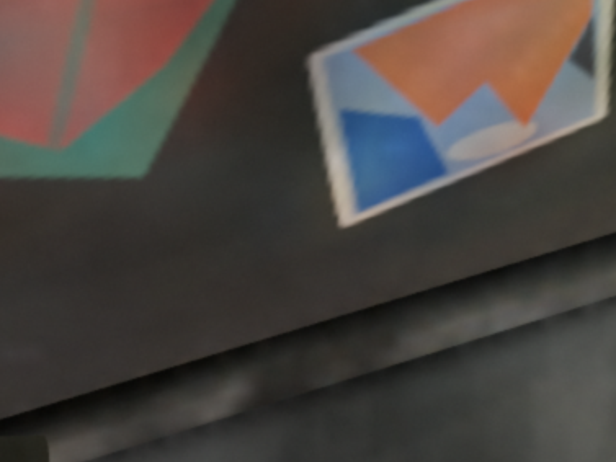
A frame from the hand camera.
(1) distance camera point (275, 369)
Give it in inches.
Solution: 9.5 inches
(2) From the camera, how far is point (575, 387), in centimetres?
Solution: 25.0 centimetres
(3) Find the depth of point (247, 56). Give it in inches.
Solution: 7.0 inches
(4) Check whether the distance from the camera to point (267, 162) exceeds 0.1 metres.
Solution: yes
